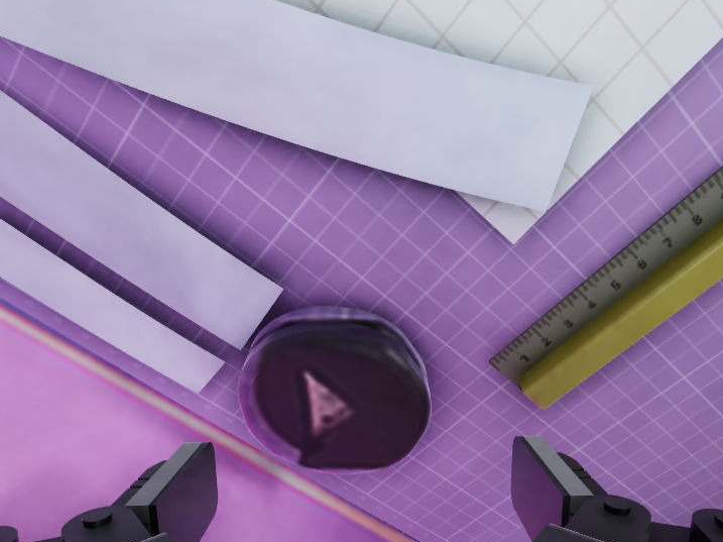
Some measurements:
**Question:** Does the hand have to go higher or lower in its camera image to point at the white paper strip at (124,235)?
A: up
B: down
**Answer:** A

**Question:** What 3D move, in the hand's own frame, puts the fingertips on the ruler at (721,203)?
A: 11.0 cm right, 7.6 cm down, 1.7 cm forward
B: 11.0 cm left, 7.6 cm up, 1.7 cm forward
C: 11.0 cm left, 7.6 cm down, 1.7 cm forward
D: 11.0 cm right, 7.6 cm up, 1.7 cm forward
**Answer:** D

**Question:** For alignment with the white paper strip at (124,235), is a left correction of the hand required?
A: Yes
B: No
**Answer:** A

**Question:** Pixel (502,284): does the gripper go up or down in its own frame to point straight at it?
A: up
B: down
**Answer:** A

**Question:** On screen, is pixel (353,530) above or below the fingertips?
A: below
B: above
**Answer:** A

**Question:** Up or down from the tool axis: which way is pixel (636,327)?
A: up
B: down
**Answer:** A

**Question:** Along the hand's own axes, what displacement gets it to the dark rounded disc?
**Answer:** 0.0 cm left, 1.8 cm up, 2.1 cm forward.

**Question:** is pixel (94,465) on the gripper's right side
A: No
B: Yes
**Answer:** A

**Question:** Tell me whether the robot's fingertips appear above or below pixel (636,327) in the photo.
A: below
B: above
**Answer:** A

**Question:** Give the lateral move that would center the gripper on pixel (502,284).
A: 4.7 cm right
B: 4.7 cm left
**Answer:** A

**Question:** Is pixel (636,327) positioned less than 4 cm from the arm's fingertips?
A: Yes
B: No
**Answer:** B

